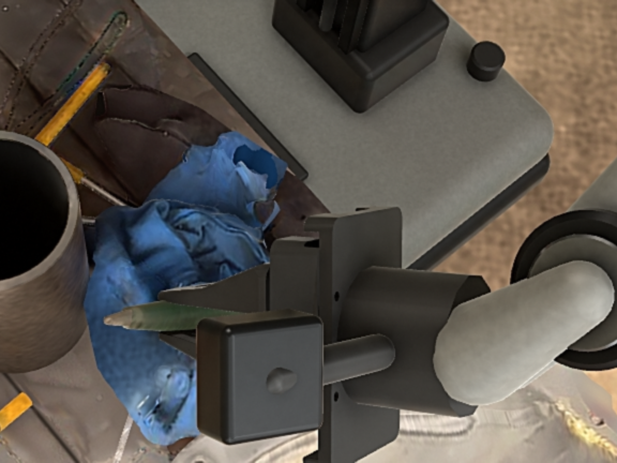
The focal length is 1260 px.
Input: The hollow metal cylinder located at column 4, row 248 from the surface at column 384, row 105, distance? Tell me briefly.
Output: Approximately 71.2 centimeters.
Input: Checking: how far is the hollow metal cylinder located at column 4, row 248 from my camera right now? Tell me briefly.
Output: Depth: 80.1 centimeters.
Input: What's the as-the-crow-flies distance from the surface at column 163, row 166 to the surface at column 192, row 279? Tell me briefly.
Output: About 10.8 centimeters.
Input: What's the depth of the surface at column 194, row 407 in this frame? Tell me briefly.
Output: It's about 73.4 centimeters away.
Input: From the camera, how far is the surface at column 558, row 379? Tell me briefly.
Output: Maybe 67.8 centimeters.
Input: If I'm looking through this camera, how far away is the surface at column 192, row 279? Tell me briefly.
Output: The surface at column 192, row 279 sits about 75.9 centimeters away.
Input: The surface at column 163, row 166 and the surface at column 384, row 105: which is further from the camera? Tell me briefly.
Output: My answer is the surface at column 384, row 105.
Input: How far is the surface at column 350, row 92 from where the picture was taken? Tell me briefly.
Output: About 140.3 centimeters from the camera.
